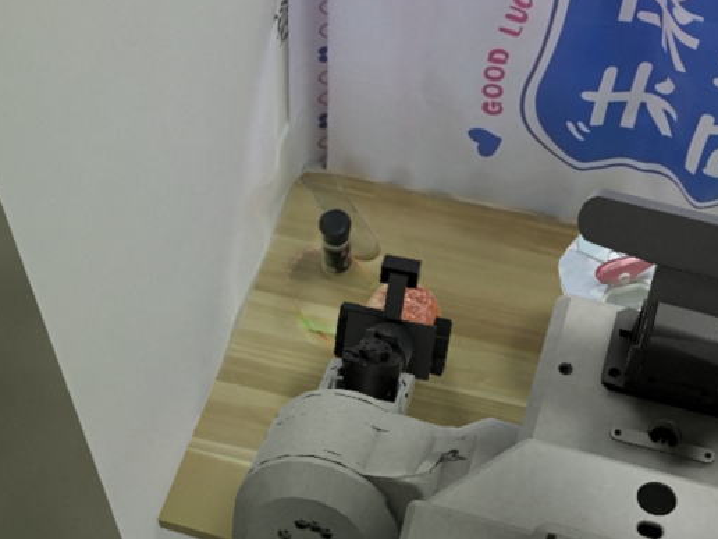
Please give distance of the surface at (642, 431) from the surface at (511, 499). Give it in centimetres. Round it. 15
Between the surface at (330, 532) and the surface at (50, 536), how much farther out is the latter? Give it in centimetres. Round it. 156
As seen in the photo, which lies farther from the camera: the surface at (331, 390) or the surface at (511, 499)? surface at (331, 390)
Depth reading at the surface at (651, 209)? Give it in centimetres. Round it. 96
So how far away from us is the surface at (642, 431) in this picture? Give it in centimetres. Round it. 101
